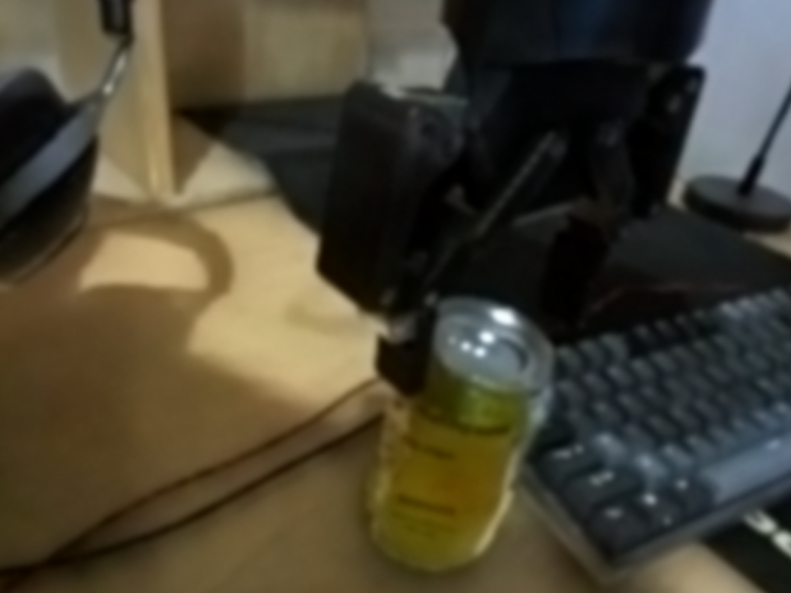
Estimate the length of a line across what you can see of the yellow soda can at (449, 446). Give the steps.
True span ≈ 12.2 cm
Opposite edges: (401, 560), (509, 310)
Span in pixels = √((509 - 401)² + (560 - 310)²) = 272 px
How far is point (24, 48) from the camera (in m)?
0.684
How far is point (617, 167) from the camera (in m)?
0.213
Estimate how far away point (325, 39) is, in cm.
84.2
